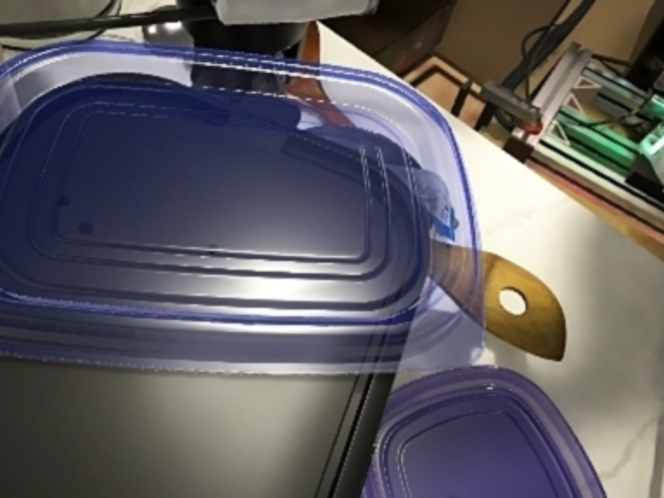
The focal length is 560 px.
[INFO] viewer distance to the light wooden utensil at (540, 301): 39.4 centimeters
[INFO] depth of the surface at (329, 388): 14.5 centimeters
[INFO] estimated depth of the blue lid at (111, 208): 15.7 centimeters
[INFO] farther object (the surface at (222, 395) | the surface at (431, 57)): the surface at (431, 57)
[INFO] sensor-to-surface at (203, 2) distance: 27.2 centimeters
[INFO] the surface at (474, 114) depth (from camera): 196.0 centimeters
